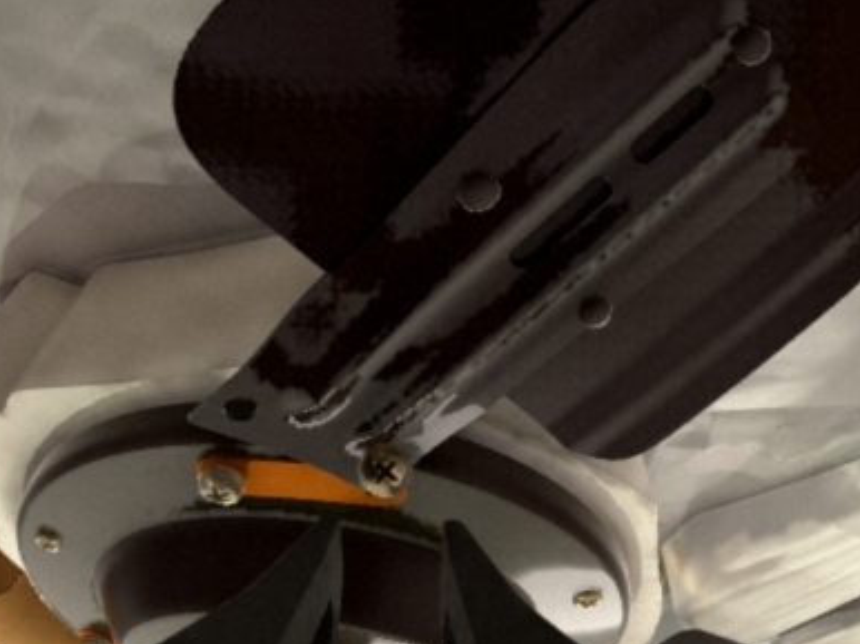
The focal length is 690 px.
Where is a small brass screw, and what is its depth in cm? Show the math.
Location: (379, 480)
Edge pixels: (385, 443), (385, 499)
Apparent size = 499 - 443 = 56 px
True size ≈ 1.0 cm
Depth = focal length × true size / apparent size = 690 × 1.0 / 56 = 12.3 cm
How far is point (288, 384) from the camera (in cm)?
11.0
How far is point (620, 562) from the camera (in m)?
0.17
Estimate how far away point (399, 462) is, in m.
0.12
